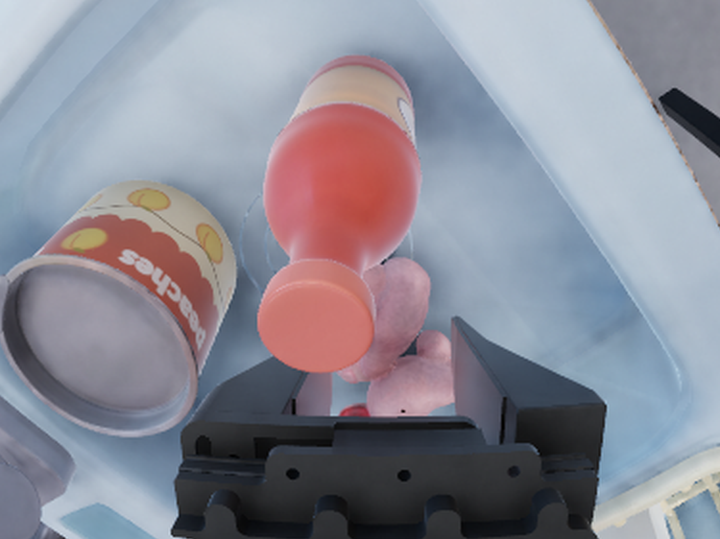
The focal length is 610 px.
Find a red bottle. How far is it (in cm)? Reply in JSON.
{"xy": [310, 188], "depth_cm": 10.7}
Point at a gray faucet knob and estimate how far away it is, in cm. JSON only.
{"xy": [0, 515], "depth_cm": 12.8}
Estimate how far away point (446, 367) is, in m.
0.208
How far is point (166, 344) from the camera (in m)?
0.164
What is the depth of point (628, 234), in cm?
13.8
